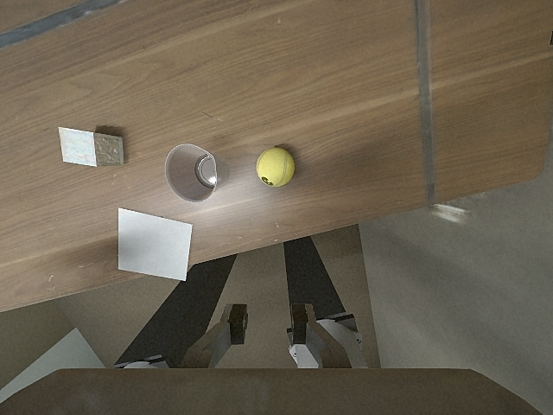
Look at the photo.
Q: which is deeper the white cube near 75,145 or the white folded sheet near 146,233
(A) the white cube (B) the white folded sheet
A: B
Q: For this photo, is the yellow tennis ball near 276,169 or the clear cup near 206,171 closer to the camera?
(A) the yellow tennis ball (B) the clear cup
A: A
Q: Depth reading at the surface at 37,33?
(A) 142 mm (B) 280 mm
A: B
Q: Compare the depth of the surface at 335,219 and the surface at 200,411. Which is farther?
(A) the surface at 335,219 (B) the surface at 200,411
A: A
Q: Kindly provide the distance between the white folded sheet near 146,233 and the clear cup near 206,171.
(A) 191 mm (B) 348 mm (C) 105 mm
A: A
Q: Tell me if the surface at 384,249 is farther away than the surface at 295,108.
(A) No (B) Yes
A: B
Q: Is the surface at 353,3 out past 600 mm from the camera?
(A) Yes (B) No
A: B
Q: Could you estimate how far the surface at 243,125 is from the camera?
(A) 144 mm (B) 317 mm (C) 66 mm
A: B
